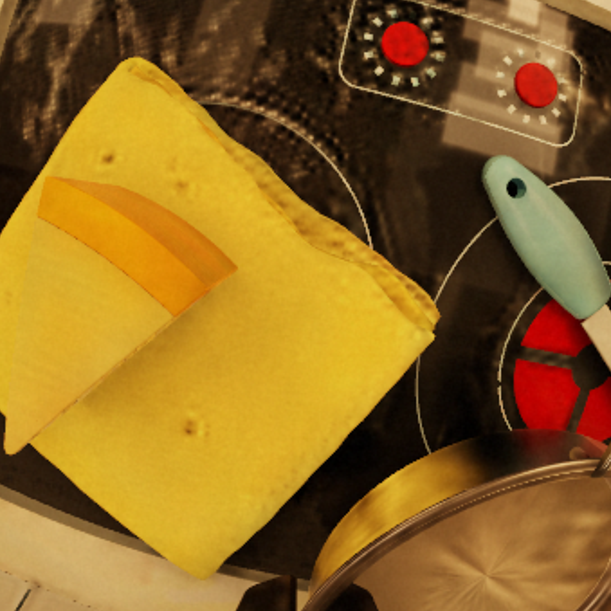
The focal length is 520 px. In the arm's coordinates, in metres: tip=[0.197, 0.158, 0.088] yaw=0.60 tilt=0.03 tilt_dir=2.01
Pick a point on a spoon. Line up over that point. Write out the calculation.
Spoon: pixel (554, 260)
Where the gripper would land: (307, 530)
Gap right in the image ≈ 0.062 m
Gap up in the image ≈ 0.079 m
Image right, in the arm's axes = (cos(yaw), sin(yaw)) = (cos(0.60), sin(0.60)) = (0.825, 0.565)
Image up, in the arm's axes = (-sin(yaw), cos(yaw)) = (-0.565, 0.825)
Move = gap right × image right + gap up × image up = 0.062 × (0.825, 0.565) + 0.079 × (-0.565, 0.825) = (0.007, 0.100) m
Goal = tip + move = (0.197, 0.158) + (0.007, 0.100) = (0.204, 0.258) m
Length of the move = √(0.007² + 0.100²) = 0.100 m
Lined up already (within 0.02 m)? 0.100 ≥ 0.02, so no
